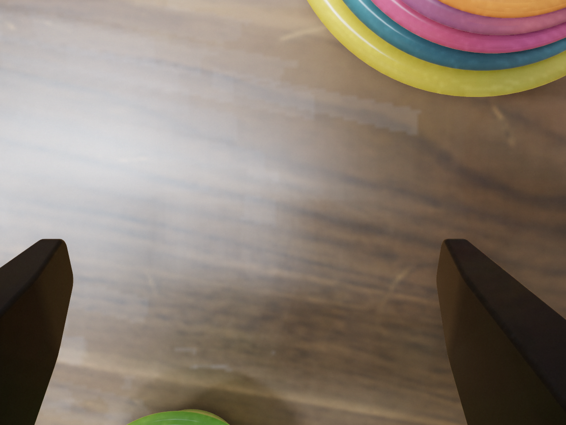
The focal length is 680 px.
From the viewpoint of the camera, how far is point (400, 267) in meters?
0.200

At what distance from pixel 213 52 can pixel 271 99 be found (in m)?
0.021

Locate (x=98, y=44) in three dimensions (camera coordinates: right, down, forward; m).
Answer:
(-0.052, -0.047, 0.192)

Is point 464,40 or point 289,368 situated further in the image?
point 289,368

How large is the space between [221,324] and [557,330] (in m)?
0.122

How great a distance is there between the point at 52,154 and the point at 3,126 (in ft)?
0.051

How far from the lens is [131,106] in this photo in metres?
0.194

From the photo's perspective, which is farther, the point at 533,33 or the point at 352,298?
the point at 352,298

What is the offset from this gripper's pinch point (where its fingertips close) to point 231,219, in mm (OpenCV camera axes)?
(-10, -7, 71)

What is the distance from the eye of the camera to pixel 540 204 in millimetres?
198

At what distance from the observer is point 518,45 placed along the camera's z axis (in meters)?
0.136

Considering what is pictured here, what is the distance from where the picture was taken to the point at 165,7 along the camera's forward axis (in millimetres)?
191

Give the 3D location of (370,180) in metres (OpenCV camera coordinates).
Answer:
(0.025, -0.009, 0.197)

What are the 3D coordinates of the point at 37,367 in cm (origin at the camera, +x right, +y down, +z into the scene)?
(-4.0, 2.5, 11.1)

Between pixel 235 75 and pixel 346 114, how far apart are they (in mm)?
33

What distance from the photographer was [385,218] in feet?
0.651

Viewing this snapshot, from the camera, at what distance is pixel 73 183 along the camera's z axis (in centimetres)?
19.6

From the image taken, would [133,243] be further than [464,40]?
Yes

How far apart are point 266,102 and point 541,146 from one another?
80mm

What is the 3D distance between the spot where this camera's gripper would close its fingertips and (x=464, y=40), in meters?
0.060

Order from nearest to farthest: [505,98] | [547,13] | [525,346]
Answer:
[525,346], [547,13], [505,98]

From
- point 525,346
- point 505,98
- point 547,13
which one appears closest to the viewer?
point 525,346

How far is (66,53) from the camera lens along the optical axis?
7.57 inches

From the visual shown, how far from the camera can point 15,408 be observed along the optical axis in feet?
0.344

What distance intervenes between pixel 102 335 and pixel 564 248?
138mm

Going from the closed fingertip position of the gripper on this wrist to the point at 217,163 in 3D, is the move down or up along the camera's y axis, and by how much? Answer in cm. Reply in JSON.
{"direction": "up", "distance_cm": 2.3}

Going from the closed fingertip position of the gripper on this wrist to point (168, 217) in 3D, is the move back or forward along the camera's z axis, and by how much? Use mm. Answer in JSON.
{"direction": "forward", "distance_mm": 71}
